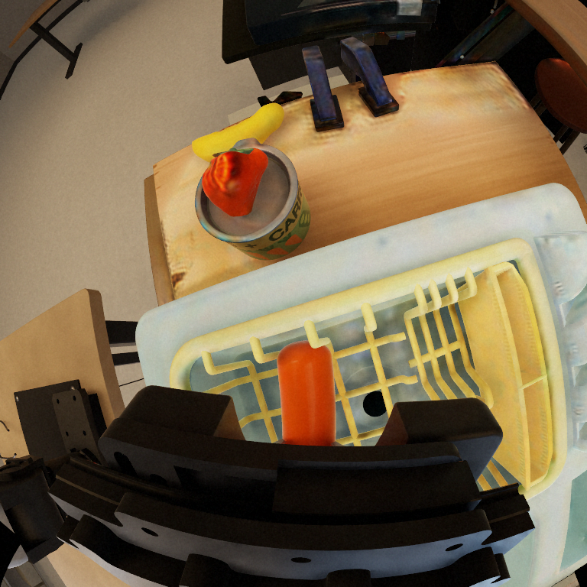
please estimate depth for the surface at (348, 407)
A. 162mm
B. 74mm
A
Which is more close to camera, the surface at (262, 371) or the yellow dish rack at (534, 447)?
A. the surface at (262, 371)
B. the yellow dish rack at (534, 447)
B
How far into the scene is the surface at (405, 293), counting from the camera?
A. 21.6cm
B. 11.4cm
B
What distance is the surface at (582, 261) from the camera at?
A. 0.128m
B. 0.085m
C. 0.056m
B
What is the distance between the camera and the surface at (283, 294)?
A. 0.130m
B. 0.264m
A
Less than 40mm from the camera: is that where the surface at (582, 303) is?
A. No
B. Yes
A
